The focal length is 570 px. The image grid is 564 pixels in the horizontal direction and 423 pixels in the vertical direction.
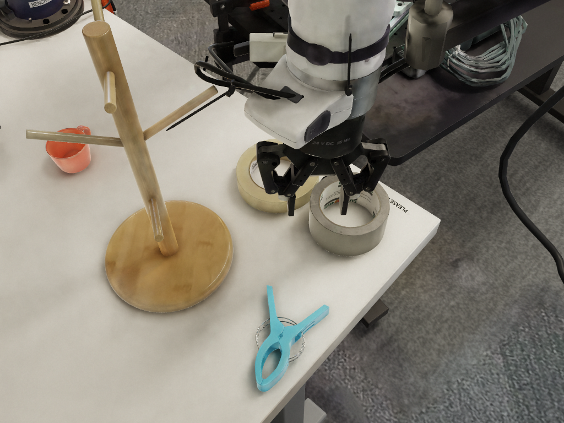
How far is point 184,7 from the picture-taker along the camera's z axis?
228.7 centimetres

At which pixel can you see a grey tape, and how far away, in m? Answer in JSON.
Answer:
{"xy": [347, 236], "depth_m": 0.702}

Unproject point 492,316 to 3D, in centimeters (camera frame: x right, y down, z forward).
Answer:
(54.4, 27.3, 148.3)

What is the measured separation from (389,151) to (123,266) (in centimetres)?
40.5

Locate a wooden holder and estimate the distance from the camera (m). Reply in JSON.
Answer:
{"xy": [182, 271], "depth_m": 0.717}

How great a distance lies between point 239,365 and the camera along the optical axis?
65.9 cm

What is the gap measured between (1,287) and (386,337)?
3.233 ft

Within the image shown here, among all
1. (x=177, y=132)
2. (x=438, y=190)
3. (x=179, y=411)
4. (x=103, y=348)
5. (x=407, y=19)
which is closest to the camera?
(x=179, y=411)

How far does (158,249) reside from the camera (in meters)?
0.74

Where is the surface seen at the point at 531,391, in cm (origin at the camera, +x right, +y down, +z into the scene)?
(59.7, 43.1, 136.8)

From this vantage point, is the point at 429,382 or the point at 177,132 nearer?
the point at 177,132

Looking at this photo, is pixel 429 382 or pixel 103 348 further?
pixel 429 382

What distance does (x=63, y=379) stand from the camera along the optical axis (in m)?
0.65

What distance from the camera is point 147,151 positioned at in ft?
1.92

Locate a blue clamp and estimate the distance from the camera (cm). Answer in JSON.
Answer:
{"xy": [281, 340], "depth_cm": 65.3}

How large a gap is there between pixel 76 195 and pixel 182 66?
29.7 cm

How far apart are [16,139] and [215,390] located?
510 millimetres

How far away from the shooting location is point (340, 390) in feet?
4.52

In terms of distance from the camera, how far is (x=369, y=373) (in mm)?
1402

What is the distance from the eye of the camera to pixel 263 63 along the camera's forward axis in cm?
111.1
